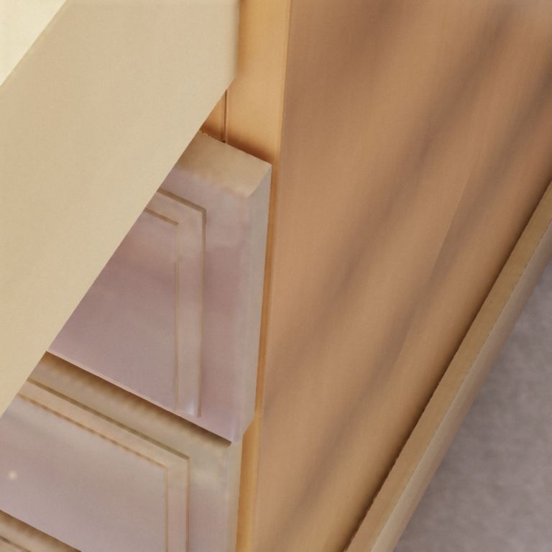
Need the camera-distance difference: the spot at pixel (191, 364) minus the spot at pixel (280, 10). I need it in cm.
13.2

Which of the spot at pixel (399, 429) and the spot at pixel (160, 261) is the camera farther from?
spot at pixel (399, 429)

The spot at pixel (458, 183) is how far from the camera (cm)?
88.0

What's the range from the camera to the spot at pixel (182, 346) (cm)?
65.4

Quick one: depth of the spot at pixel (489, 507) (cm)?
117.2

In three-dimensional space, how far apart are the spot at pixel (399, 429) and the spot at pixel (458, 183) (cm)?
19.5

